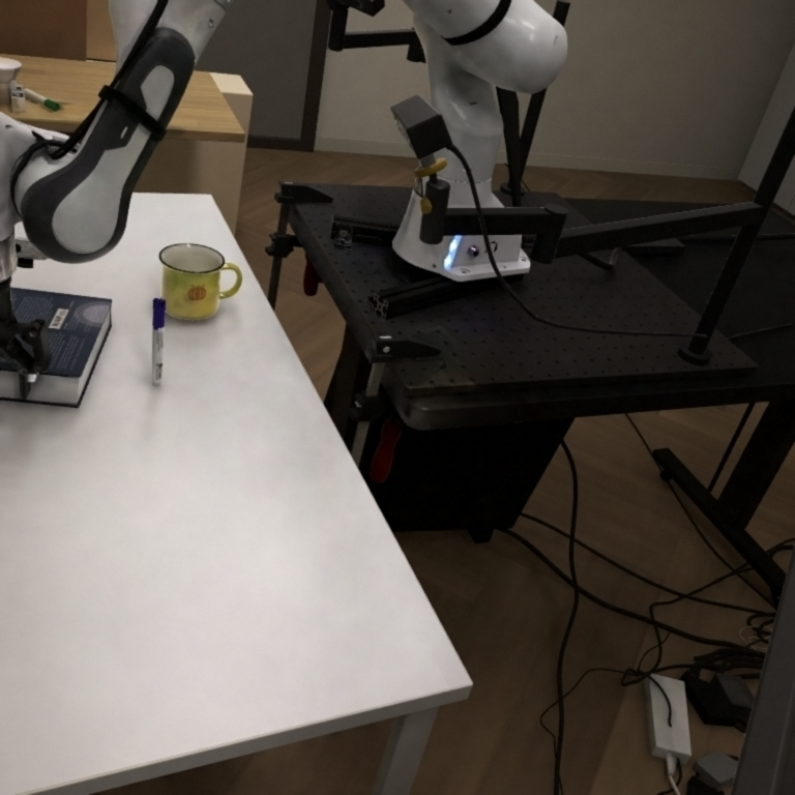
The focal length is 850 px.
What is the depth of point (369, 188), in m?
1.623
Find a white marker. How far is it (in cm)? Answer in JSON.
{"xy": [158, 367], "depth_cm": 113.3}
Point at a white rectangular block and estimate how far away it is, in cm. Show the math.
Pixel: (663, 739)
Edges: (648, 727), (688, 723)
Span in pixels = √((688 - 648)² + (727 - 723)²) = 40 px
Physical span ≈ 8.1 cm
Distance from the camera = focal length · physical span / span in pixels = 850 · 8.1 / 40 = 172.1 cm
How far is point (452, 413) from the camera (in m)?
1.109
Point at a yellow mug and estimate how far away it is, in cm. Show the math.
Pixel: (190, 286)
Edges: (161, 281), (241, 281)
Span in pixels = 241 - 161 = 80 px
Physical span ≈ 12.3 cm
Distance from the camera = focal length · physical span / span in pixels = 850 · 12.3 / 80 = 130.7 cm
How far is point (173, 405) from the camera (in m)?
1.126
